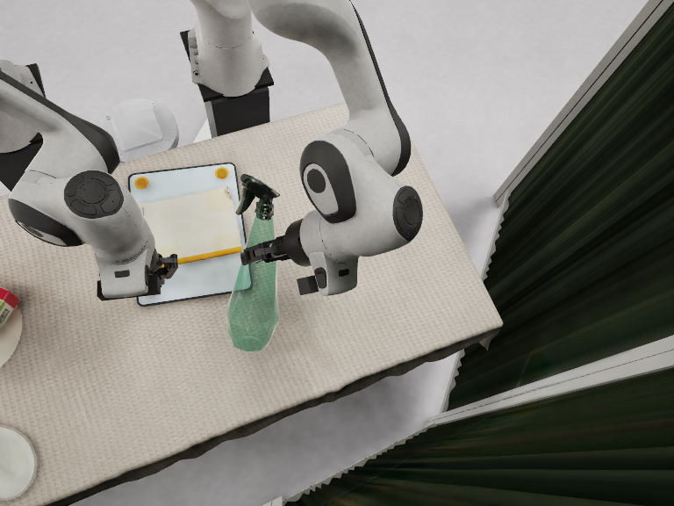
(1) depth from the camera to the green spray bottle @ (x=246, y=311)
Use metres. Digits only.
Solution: 0.929
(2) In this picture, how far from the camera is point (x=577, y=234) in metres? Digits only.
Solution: 1.160
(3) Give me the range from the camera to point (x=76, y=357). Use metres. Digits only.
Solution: 1.022
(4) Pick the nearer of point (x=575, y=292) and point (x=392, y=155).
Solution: point (x=392, y=155)
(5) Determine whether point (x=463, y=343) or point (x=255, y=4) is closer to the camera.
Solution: point (x=255, y=4)
